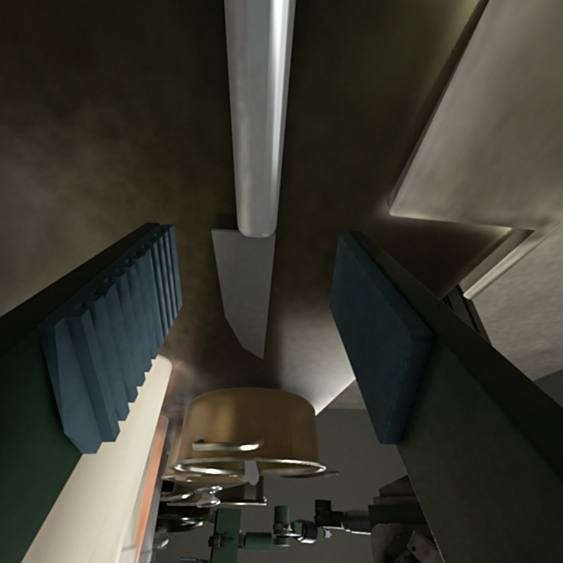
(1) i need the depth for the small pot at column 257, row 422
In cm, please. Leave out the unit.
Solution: 36.2
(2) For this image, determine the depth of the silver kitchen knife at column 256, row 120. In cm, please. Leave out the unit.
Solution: 10.6
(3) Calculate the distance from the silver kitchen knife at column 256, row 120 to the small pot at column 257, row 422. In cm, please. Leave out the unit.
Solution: 34.1
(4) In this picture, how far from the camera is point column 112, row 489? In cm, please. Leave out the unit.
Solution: 22.9
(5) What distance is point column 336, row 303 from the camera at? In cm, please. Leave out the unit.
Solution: 8.2
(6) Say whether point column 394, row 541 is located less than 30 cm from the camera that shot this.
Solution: no
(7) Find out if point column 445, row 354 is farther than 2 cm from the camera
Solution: yes
